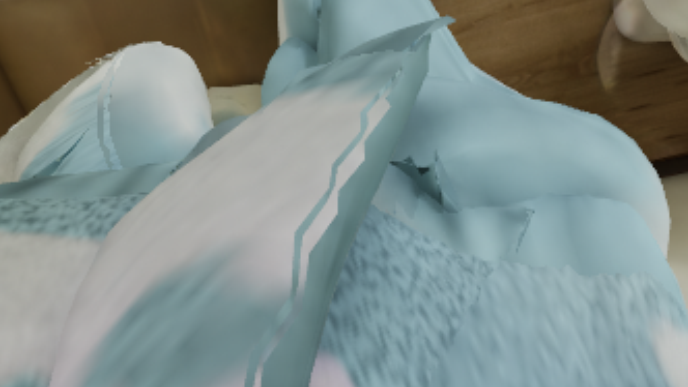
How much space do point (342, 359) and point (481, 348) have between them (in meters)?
0.027

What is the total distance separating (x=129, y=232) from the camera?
3.36 inches

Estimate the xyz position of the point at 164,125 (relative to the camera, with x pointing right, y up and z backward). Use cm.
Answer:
(-6.8, 2.5, -19.0)

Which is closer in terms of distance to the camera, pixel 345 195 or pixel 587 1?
pixel 345 195

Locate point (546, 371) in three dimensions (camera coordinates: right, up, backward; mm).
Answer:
(38, -34, -88)

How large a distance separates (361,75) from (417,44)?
0.011 metres

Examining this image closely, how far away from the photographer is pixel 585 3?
4.163ft

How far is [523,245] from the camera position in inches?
4.05

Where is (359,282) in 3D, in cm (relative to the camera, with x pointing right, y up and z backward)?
(0.3, -1.7, -9.0)

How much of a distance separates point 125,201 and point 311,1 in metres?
0.133

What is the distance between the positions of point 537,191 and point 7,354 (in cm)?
10.5

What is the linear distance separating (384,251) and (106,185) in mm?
65

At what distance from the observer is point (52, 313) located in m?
0.076

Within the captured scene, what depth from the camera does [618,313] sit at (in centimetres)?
9.6

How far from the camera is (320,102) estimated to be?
8.5cm

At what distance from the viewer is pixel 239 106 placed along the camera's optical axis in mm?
853

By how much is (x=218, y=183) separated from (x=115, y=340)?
0.029m

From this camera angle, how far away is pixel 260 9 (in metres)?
0.858

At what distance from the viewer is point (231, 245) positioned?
66 mm
